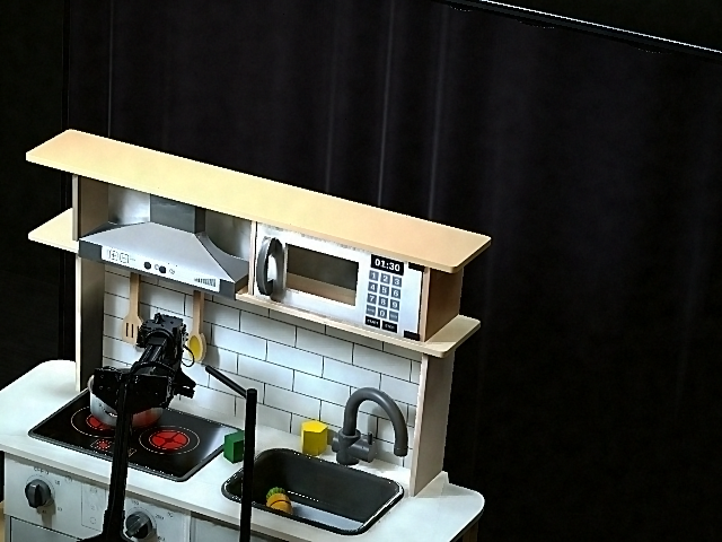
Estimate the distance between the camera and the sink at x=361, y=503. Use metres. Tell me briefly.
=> 4.15 m or so.
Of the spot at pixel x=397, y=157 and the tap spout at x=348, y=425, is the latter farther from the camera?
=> Nope
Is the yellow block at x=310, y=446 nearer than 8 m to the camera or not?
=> Yep
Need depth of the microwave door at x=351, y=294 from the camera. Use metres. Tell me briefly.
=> 4.01 m from the camera.
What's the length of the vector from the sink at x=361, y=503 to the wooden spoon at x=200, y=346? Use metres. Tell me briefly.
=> Just about 0.36 m.
